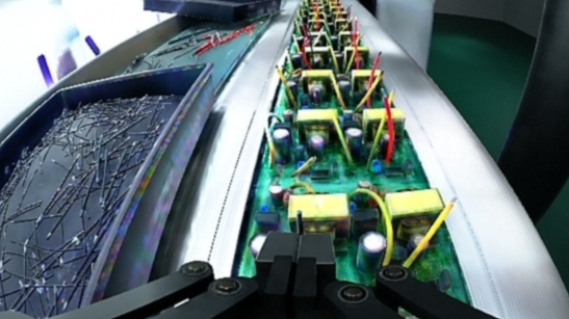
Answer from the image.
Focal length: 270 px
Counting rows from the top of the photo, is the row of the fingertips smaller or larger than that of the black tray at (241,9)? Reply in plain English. The row number is larger for the fingertips.
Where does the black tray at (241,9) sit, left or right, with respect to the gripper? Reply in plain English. With the gripper as reference, the black tray at (241,9) sits to the left.
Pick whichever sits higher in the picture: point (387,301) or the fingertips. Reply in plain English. The fingertips are higher in the picture.
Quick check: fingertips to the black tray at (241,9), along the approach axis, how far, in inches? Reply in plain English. Only counting the approach direction, the black tray at (241,9) is forward of the fingertip plane by 12.9 in.
